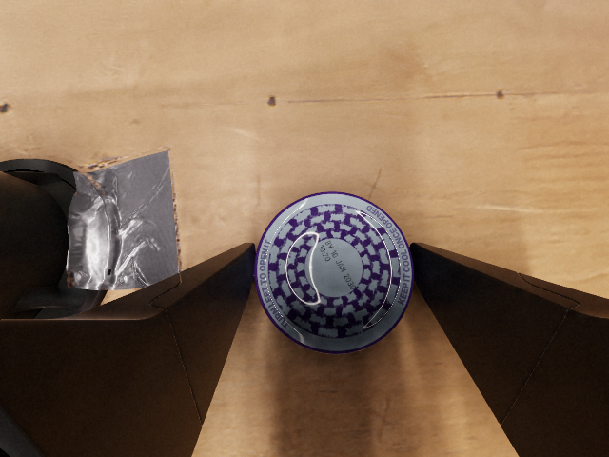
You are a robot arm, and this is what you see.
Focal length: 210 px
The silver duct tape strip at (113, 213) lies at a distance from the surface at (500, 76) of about 232mm.
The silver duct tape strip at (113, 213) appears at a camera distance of 107mm.
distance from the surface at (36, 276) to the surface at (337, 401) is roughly 135mm
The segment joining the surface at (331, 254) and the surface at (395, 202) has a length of 51mm.
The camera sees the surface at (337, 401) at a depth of 94mm.
